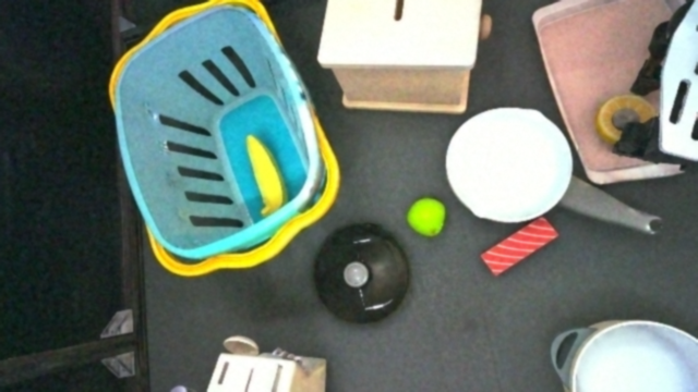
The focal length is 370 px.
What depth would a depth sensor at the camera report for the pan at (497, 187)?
About 40.5 centimetres.
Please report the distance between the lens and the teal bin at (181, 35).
About 39.3 centimetres.
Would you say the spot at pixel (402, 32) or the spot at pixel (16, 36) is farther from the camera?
The spot at pixel (16, 36).
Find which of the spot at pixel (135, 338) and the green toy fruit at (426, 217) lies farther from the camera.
The spot at pixel (135, 338).
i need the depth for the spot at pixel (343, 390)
About 40.2 centimetres.
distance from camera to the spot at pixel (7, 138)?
About 38.1 centimetres.
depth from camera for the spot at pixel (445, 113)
About 43.8 centimetres.
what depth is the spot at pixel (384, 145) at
About 44.7 centimetres.
